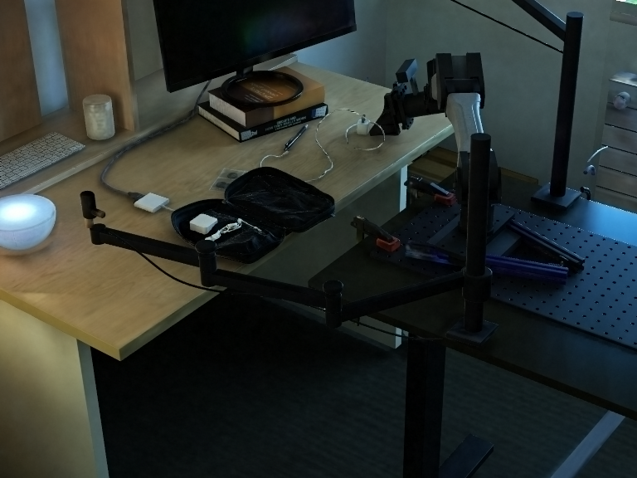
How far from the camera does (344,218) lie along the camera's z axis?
3.19 metres

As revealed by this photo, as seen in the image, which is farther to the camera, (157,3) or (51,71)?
(51,71)

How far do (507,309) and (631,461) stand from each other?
1.06 m

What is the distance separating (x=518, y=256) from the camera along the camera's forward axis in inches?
86.87

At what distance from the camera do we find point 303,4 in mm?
2792

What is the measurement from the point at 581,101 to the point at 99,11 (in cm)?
170.9

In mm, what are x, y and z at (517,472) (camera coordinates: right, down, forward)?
(495, 582, 2890)

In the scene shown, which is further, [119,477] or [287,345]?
[287,345]

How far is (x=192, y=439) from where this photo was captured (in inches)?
118.52

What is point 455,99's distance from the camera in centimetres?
231.3

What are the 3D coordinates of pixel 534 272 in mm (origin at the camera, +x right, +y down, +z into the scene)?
(397, 62, 2131)

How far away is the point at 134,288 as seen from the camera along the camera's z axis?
2.23m

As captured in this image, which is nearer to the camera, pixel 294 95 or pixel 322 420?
pixel 294 95

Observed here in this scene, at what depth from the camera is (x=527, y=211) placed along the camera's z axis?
2.37 metres

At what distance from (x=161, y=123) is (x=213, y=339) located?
814 mm

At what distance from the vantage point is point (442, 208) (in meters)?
2.37

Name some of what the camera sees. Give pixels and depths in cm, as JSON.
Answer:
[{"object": "book", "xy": [299, 114], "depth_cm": 282.3}, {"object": "grey cable", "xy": [136, 196], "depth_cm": 251.8}, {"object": "white bowl lamp", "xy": [19, 212], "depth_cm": 233.5}, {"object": "white jar", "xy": [95, 125], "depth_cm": 270.9}, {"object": "black case", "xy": [265, 192], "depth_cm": 251.2}, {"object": "white keyboard", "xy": [12, 167], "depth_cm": 259.9}]

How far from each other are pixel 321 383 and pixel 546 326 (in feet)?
4.16
